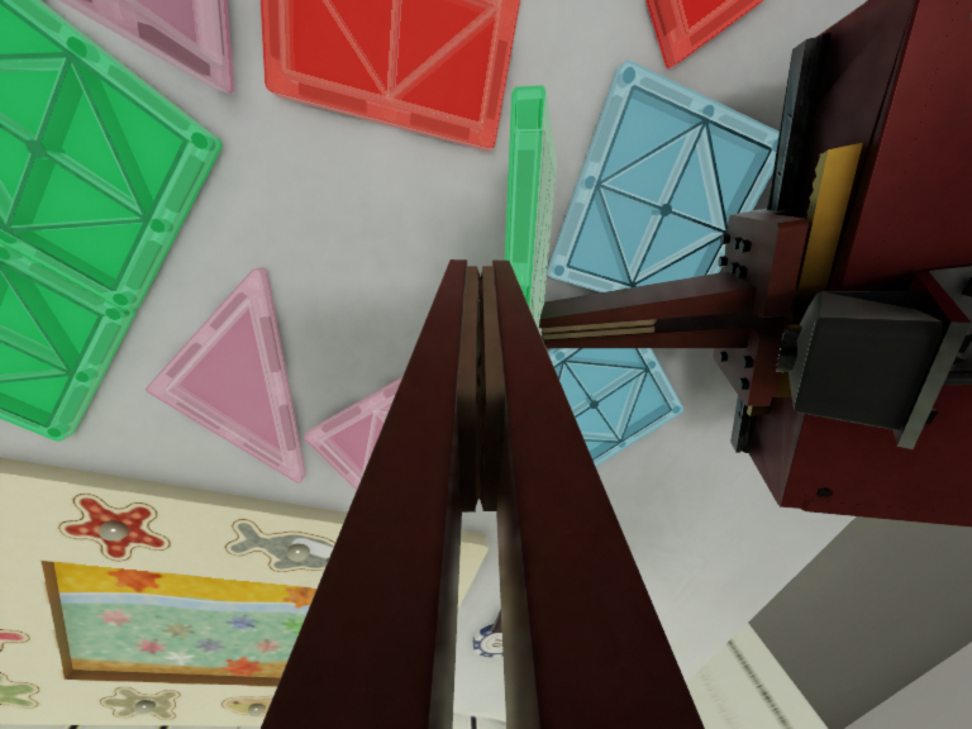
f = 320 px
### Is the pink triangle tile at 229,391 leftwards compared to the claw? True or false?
True

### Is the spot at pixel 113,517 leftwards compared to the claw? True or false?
True

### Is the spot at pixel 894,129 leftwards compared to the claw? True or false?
False

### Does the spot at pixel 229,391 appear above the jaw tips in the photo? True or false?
False

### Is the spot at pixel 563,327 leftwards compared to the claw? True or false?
False

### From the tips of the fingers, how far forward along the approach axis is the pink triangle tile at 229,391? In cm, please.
4.4 centimetres

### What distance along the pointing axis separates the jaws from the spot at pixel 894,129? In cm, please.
1.9 centimetres

